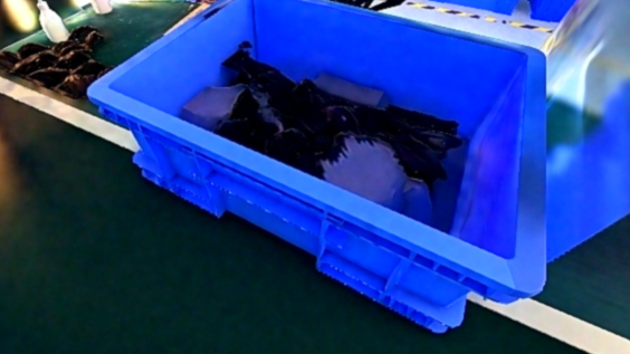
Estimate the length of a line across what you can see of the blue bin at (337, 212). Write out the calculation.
Real size ≈ 40.8 cm
Opposite edges: (90, 99), (546, 203)
Size in pixels = √((546 - 90)² + (203 - 99)²) = 468 px
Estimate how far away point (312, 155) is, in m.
0.40
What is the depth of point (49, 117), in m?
0.54
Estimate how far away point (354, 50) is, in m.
0.49
